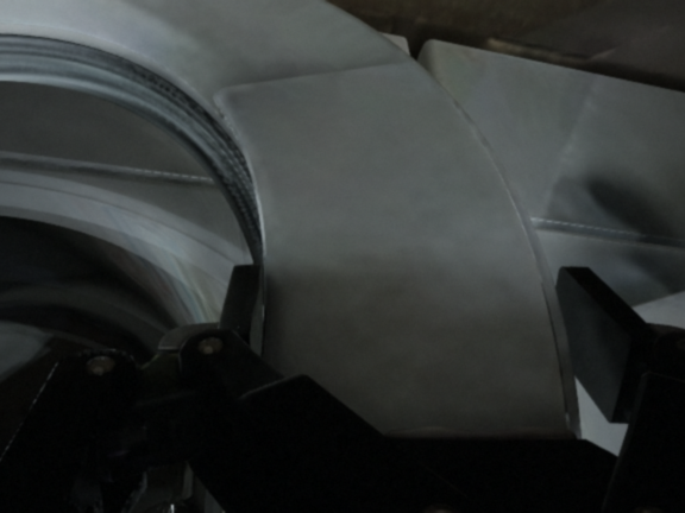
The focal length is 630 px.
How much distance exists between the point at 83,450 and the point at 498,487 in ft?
0.191

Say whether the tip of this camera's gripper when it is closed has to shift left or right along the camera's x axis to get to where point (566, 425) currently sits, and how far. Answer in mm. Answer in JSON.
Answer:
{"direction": "right", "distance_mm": 29}

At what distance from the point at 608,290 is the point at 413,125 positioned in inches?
2.90

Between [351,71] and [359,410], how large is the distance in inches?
4.75

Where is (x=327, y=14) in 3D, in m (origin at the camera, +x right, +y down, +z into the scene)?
(-0.006, -0.090, 0.235)

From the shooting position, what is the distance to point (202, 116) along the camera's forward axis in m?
0.252

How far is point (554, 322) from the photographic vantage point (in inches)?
5.87

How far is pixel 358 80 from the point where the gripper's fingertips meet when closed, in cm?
7.5

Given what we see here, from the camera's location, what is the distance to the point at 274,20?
9.42 inches

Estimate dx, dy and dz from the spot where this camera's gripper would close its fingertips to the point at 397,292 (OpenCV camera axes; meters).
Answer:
(-0.003, 0.001, -0.021)

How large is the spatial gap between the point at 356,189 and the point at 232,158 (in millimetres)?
82

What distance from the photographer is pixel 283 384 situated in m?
0.098

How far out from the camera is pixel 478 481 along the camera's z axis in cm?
8.9

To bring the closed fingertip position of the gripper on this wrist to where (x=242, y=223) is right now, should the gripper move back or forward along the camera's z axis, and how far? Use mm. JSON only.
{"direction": "forward", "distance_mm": 62}

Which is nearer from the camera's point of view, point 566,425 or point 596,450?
point 596,450

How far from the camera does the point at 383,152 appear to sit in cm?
18.3

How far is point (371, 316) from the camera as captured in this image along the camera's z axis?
0.149 meters

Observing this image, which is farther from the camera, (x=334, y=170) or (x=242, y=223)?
(x=242, y=223)

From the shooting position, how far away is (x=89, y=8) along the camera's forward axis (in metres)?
0.277

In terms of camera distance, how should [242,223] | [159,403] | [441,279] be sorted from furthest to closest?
[242,223], [441,279], [159,403]

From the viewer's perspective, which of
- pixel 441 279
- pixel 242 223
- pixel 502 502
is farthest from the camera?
pixel 242 223

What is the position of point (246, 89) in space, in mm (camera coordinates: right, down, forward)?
(-32, -56, 210)

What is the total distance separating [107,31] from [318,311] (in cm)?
19.4

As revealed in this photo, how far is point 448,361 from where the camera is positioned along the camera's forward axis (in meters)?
0.141

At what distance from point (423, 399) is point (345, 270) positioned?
0.038 metres

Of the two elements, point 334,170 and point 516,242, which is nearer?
point 516,242

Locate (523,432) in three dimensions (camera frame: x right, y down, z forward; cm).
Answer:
(2.9, 2.8, 10.1)
